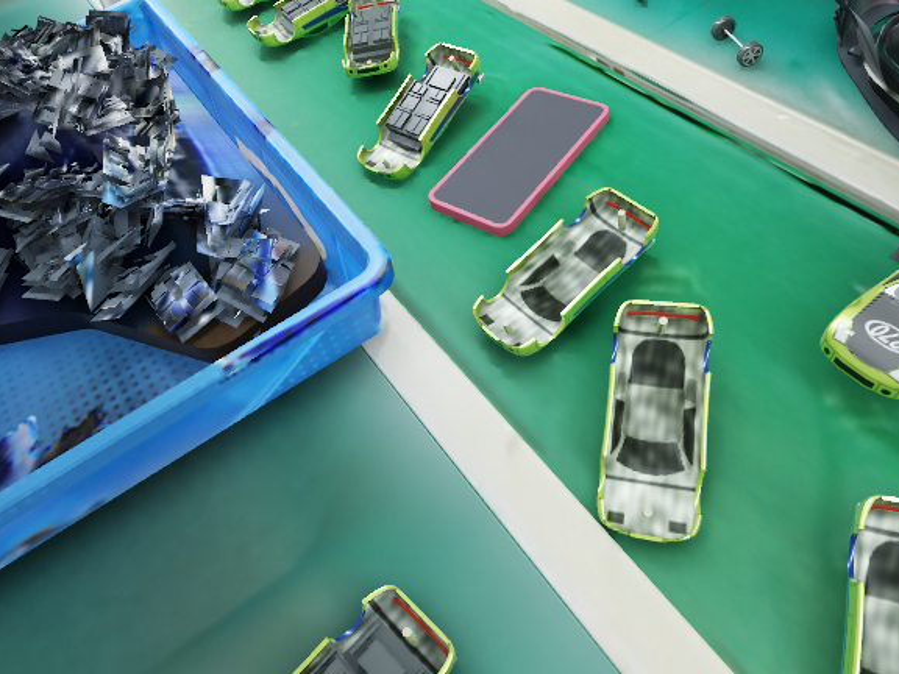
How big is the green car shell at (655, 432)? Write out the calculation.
Physical size ≈ 14.0 cm
Edge pixels: (647, 539), (665, 303)
Apparent size = √((665 - 647)² + (539 - 303)²) = 237 px
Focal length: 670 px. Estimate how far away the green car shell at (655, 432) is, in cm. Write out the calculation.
Depth = focal length × physical size / apparent size = 670 × 14.0 / 237 = 39.6 cm
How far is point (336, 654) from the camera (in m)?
0.338
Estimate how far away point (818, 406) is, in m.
0.400
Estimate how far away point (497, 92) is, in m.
0.642
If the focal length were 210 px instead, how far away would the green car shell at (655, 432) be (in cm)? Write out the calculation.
Depth = focal length × physical size / apparent size = 210 × 14.0 / 237 = 12.4 cm
